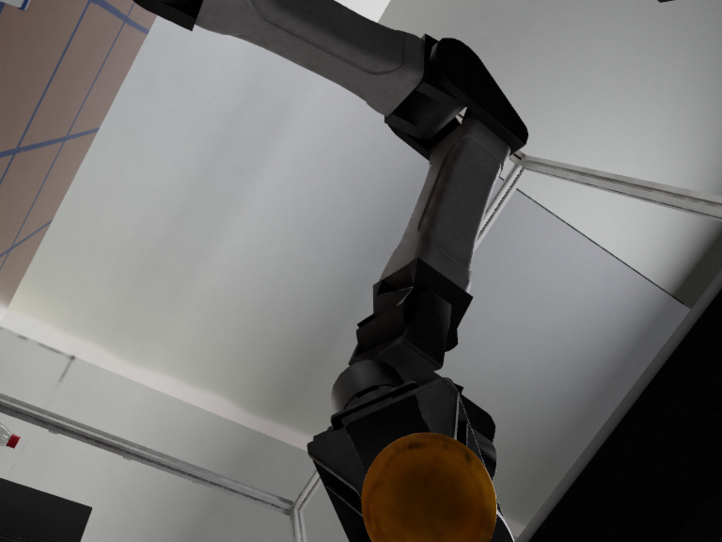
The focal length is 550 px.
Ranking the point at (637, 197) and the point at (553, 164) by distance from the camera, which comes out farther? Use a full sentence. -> Between the point at (637, 197) and the point at (553, 164), the more distant from the lens is the point at (553, 164).
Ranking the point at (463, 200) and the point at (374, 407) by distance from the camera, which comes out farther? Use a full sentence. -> Between the point at (463, 200) and the point at (374, 407), the more distant from the lens is the point at (463, 200).
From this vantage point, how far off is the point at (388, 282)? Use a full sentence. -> The distance from the camera to the point at (388, 282) is 0.457 metres.
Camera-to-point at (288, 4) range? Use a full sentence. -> Measured from the camera, the point at (288, 4) is 0.453 metres away.
